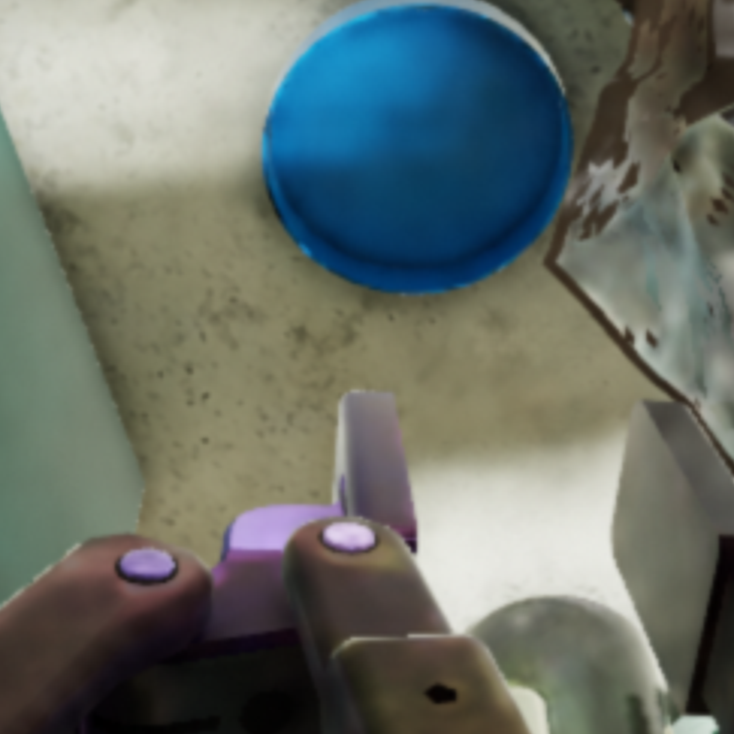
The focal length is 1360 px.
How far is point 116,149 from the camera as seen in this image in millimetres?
441

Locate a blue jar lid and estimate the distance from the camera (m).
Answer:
(412, 101), 0.430 m

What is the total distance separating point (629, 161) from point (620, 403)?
215mm

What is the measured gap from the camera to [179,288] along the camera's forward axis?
46.8 centimetres

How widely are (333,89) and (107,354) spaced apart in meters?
0.13

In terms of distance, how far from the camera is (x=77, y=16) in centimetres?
41.8

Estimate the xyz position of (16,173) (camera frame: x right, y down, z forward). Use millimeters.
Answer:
(-113, -62, 435)

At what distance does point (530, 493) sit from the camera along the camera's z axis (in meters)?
0.51

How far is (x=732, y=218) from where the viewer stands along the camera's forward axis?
0.31 metres

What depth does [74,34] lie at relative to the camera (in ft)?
1.38

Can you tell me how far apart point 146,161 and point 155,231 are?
25 millimetres

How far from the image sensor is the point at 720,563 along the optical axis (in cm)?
13.7

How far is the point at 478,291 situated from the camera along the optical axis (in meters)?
0.47

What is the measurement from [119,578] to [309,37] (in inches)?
12.67

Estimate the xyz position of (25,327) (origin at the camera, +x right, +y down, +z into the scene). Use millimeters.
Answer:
(-105, -12, 416)
